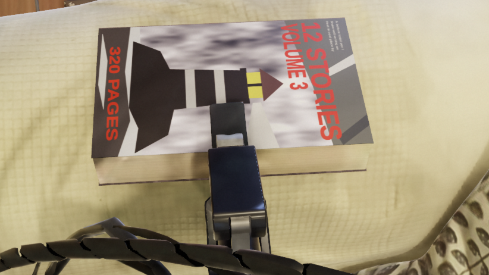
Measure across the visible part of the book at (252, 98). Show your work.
Actual size ≈ 17.1 cm
Edges: (94, 107), (362, 93)
Apparent size = √((362 − 94)² + (107 − 93)²) = 268 px
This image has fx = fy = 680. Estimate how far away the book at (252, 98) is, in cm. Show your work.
Distance = focal length × actual size ÷ apparent size = 680 × 17.1 ÷ 268 = 43.4 cm
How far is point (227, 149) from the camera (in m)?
0.375
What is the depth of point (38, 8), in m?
1.255
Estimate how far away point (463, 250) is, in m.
0.542
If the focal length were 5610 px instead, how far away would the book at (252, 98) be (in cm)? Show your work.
Distance = focal length × actual size ÷ apparent size = 5610 × 17.1 ÷ 268 = 358.0 cm
